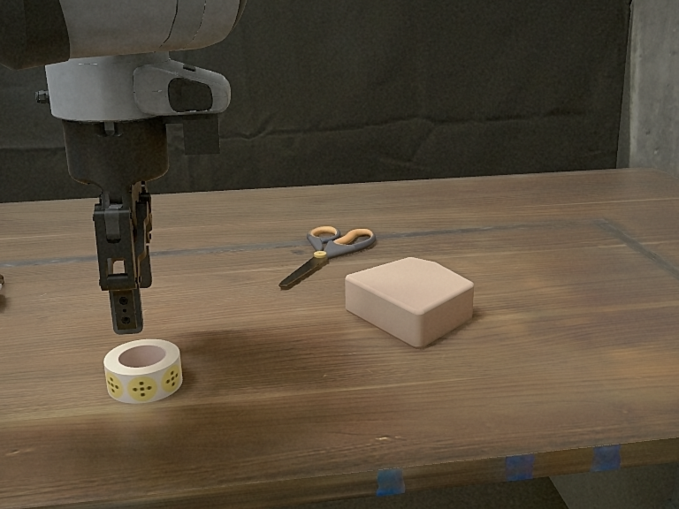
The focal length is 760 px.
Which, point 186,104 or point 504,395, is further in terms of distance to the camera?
point 504,395

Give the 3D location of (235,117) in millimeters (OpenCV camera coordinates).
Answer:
(-175, -231, 1282)

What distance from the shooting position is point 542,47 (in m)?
1.35

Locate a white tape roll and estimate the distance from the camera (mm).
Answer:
(150, 383), 626 mm

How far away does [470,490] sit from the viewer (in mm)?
1856

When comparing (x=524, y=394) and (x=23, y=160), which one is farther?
(x=23, y=160)

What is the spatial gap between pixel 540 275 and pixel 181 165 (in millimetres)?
664

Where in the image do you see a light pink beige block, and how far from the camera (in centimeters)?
(414, 290), 74.1 centimeters

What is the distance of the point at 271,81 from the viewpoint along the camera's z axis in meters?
1.28

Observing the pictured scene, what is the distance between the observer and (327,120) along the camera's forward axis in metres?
1.31

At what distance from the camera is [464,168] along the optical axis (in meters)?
1.37

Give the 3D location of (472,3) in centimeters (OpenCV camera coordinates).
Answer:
(22.8, -43.0, 130.7)

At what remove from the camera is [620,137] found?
4.774ft

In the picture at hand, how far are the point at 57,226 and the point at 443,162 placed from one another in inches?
26.09

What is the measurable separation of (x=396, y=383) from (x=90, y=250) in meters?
0.49

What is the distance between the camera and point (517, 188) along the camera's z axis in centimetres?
120.1

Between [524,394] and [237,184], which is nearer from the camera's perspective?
[524,394]

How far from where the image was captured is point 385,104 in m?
1.32

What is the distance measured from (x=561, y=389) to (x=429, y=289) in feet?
0.53
